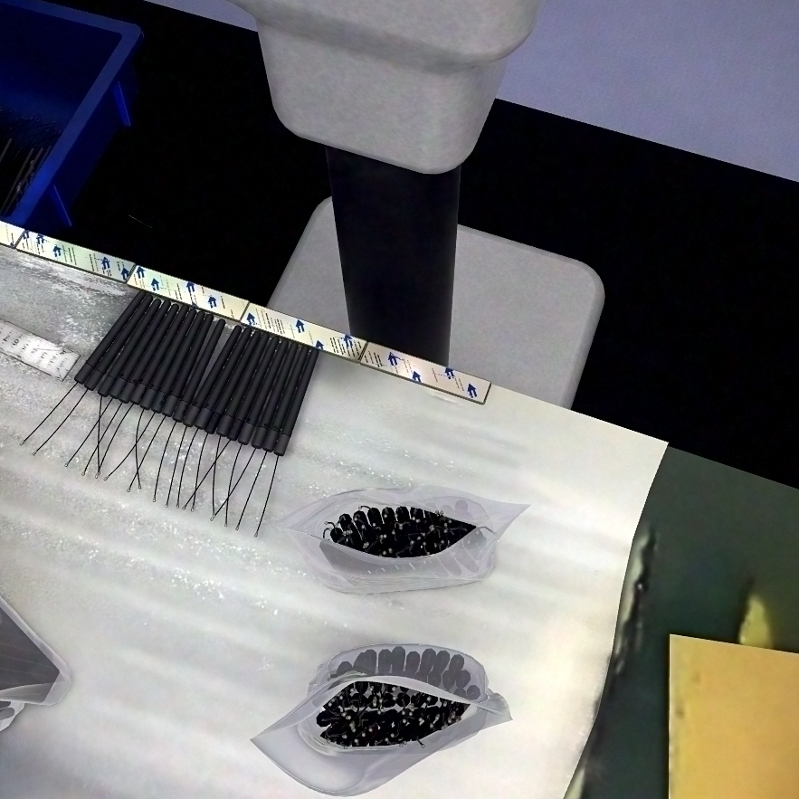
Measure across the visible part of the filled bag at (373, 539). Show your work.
Actual size ≈ 13.0 cm
Opposite edges: (294, 543), (502, 535)
Size in the image = sqrt((502 - 294)^2 + (543 - 535)^2) = 208 px
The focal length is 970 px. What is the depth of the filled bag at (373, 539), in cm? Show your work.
Depth = focal length * actual size / size in the image = 970 * 13.0 / 208 = 60.6 cm
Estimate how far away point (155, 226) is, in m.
1.463
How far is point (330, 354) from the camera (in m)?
0.855
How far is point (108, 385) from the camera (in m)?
0.837
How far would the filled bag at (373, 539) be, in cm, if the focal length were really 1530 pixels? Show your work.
Depth = focal length * actual size / size in the image = 1530 * 13.0 / 208 = 95.6 cm
